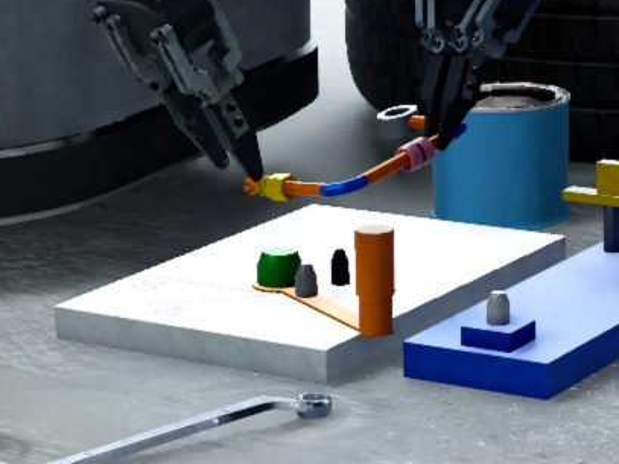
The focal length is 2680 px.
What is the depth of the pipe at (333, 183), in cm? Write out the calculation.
Physical size ≈ 7.7 cm
Endpoints: (289, 194), (407, 165)
Size in the image = √((407 - 289)² + (194 - 165)²) = 122 px
Depth = focal length × physical size / size in the image = 2680 × 7.7 / 122 = 169.1 cm
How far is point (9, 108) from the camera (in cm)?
174.8
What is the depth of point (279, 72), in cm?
202.0
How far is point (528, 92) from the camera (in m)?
1.961
